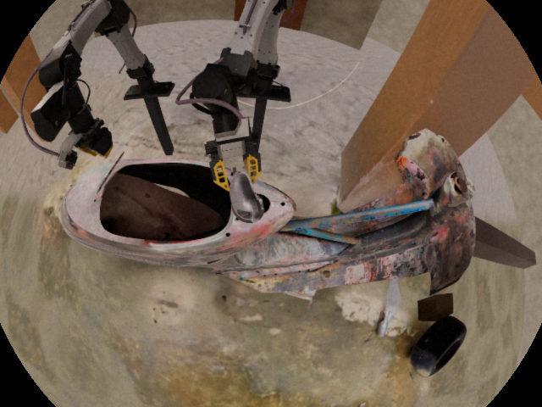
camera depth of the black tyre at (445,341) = 23.7in
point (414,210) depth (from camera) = 18.5in
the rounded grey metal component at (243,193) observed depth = 14.3in
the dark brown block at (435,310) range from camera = 31.8in
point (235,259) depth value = 28.2in
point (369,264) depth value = 30.9in
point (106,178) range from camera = 16.8in
